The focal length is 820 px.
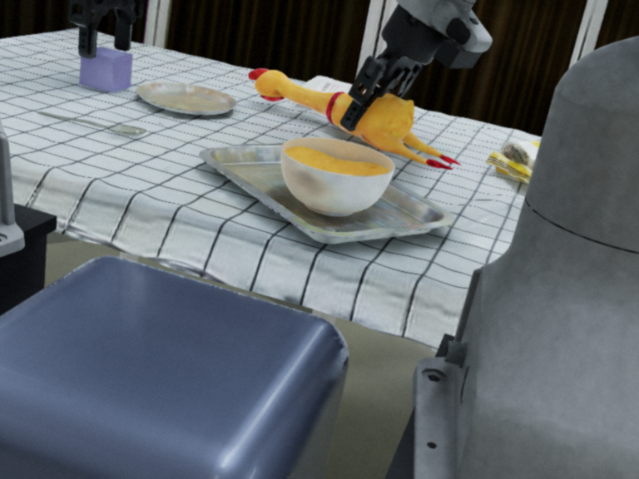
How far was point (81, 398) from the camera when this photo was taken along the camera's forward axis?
1.401 feet

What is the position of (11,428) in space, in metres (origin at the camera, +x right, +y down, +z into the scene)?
(-0.156, 0.096, 0.418)

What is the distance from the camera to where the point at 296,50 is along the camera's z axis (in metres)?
1.635

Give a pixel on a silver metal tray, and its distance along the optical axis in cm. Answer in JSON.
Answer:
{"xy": [403, 212], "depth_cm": 86.0}

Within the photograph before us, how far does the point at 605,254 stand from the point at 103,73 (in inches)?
32.71

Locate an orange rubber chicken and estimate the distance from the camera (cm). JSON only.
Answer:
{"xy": [388, 124], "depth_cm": 106.7}

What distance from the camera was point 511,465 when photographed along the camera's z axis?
41.3 cm

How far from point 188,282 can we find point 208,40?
4.125 ft

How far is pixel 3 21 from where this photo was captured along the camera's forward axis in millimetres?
1579

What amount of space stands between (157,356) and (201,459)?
0.295 ft

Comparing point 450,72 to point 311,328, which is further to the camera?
point 450,72

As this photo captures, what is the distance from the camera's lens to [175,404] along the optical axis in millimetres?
435

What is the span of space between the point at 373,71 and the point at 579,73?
59.5cm

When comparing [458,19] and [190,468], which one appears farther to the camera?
[458,19]

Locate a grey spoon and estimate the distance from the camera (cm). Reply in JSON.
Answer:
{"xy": [139, 130], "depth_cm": 95.1}

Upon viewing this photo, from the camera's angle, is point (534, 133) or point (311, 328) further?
point (534, 133)

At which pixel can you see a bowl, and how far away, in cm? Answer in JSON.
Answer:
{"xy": [309, 180], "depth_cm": 77.4}

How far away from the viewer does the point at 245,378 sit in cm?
47.0

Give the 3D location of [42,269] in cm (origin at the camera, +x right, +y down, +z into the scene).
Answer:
(-23.8, 2.6, 71.3)

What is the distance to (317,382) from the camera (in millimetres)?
498

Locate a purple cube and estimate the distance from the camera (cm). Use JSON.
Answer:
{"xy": [99, 69], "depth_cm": 110.4}

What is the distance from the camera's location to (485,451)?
16.52 inches
